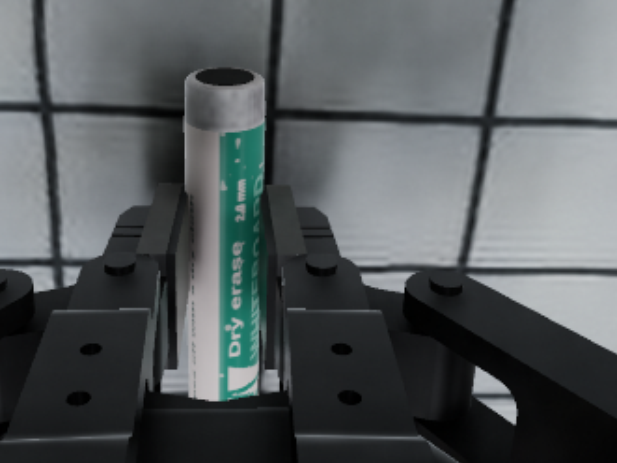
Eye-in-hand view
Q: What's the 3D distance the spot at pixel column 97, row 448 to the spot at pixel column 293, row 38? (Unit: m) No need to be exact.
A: around 0.10 meters
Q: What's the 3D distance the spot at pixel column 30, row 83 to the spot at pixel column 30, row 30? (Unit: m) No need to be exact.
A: around 0.01 meters
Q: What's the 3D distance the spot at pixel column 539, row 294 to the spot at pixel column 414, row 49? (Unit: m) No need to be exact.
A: around 0.07 meters
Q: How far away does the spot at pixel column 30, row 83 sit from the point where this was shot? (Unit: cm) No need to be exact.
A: around 15 centimeters
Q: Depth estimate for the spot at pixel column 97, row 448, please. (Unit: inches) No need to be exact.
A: around 3 inches
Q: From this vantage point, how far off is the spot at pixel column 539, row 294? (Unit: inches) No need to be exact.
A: around 7 inches
